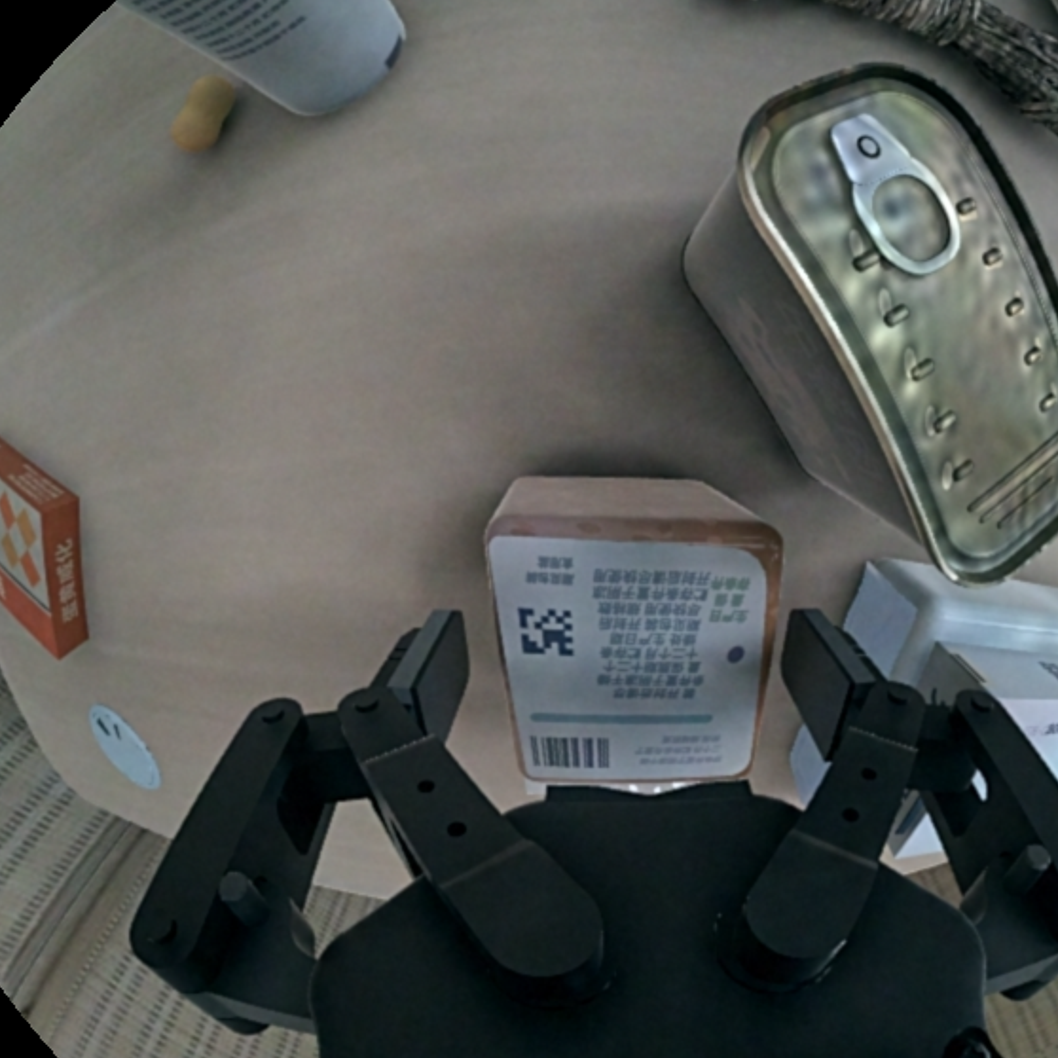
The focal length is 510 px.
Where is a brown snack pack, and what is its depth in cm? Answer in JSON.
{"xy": [620, 584], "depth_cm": 11.2}
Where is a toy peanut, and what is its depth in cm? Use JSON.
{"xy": [196, 145], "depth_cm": 9.8}
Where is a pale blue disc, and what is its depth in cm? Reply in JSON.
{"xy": [114, 746], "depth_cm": 21.4}
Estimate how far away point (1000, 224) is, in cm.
5.9
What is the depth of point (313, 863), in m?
0.071
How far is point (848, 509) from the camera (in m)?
0.160
